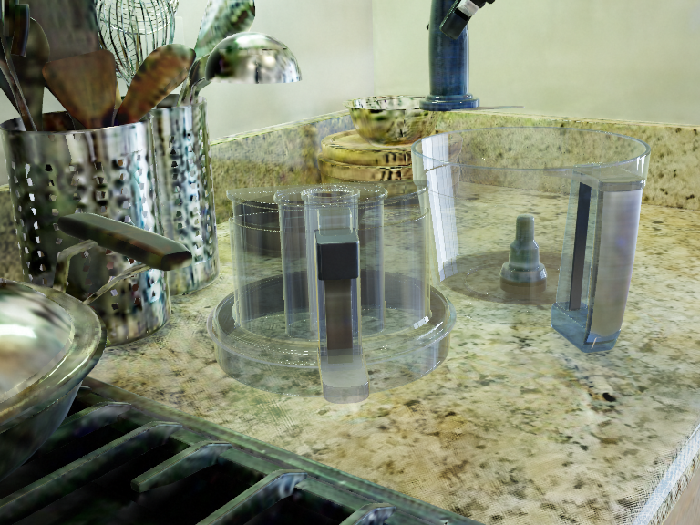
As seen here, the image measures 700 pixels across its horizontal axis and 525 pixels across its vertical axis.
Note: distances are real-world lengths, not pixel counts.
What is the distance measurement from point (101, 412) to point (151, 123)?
0.879 ft

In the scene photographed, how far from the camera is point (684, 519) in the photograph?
624 millimetres

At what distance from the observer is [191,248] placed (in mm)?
817

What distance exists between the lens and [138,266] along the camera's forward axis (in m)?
0.522

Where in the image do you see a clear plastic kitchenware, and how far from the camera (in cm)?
(365, 340), 61.7 cm

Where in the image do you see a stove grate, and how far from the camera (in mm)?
(114, 408), 551 mm

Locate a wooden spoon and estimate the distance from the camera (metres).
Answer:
[165, 70], 0.739 metres

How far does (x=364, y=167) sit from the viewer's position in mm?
1090

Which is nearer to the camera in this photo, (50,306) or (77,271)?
(50,306)

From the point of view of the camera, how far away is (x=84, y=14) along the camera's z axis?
2.421ft

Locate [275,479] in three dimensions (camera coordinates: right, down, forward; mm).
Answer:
(-39, 115, 456)

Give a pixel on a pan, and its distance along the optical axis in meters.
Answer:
[151,255], 0.511 meters

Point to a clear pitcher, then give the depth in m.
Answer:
(576, 192), 0.662 m

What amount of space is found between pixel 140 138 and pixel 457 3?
36.6 cm

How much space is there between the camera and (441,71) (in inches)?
35.08

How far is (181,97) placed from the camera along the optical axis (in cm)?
81.4

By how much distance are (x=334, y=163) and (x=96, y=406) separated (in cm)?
63.1

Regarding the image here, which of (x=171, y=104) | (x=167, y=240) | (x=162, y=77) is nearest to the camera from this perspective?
(x=167, y=240)

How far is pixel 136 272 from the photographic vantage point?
51.7cm

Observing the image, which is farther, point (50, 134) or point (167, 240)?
point (50, 134)

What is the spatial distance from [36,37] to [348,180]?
50.6 centimetres

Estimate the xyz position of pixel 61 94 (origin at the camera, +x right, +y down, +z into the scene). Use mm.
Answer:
(-233, -136, 693)
